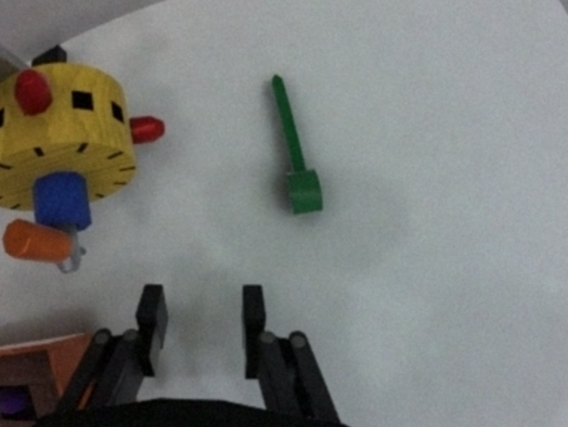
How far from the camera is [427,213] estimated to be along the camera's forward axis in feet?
0.562

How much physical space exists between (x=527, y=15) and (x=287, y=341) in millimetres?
303

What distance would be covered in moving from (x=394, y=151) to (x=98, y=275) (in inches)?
7.04

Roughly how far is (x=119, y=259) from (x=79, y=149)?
3.44 inches

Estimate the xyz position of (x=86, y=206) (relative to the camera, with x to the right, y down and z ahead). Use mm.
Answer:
(-77, -5, 118)

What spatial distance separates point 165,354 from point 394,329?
12.2 centimetres

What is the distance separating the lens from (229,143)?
0.591 feet

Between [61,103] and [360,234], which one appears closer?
[61,103]

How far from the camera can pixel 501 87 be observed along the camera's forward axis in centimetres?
18.5

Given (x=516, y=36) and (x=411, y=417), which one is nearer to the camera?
(x=411, y=417)

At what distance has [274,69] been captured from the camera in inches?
7.39

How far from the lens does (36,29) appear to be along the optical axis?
0.178m

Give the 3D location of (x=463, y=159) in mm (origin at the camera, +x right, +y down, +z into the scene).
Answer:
(103, -33, 176)

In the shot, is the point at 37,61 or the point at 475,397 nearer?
the point at 475,397

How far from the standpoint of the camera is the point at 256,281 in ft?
0.548

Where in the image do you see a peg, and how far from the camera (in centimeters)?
[30, 88], 7.9 centimeters

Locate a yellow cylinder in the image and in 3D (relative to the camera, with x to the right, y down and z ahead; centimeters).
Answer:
(31, 168), at (-8.9, -1.9, 9.8)

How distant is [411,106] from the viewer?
0.598ft

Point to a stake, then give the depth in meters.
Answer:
(308,195), 0.153 meters

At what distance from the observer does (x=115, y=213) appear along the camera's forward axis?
0.574 ft
